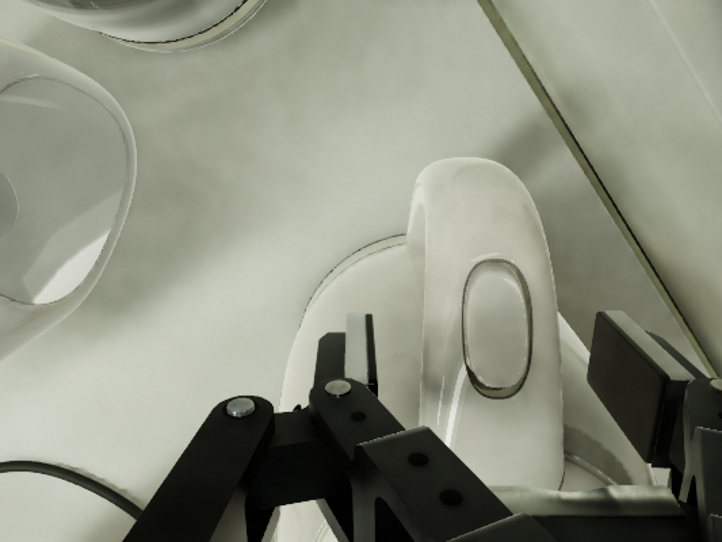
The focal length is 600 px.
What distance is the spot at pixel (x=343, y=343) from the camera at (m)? roughly 0.150 metres
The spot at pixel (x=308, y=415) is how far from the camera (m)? roughly 0.119 metres
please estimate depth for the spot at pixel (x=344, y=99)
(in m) roughly 0.360 metres
